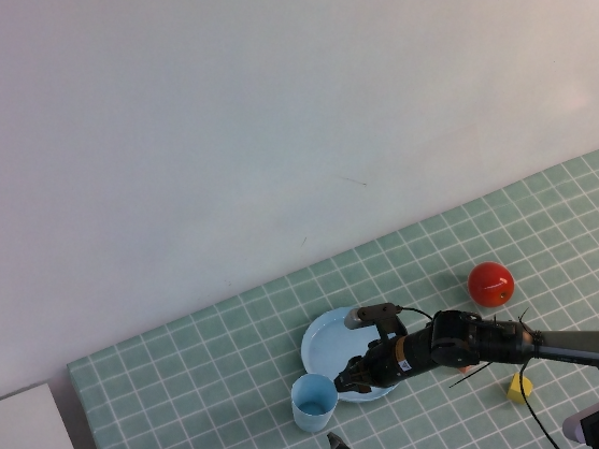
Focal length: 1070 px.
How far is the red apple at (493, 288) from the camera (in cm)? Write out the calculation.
Physical size ≈ 8.2 cm
Opposite edges: (473, 268), (506, 301)
Apparent size = sqrt((506 - 473)^2 + (301 - 268)^2) = 47 px
Depth = focal length * physical size / apparent size = 1070 * 8.2 / 47 = 186.7 cm
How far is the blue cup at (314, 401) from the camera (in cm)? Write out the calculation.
Physical size ≈ 9.6 cm
Opposite edges: (314, 373), (314, 431)
Apparent size = 431 - 373 = 58 px
Depth = focal length * physical size / apparent size = 1070 * 9.6 / 58 = 177.1 cm
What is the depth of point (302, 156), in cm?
165.7
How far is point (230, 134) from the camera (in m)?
1.531
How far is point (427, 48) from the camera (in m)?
1.595
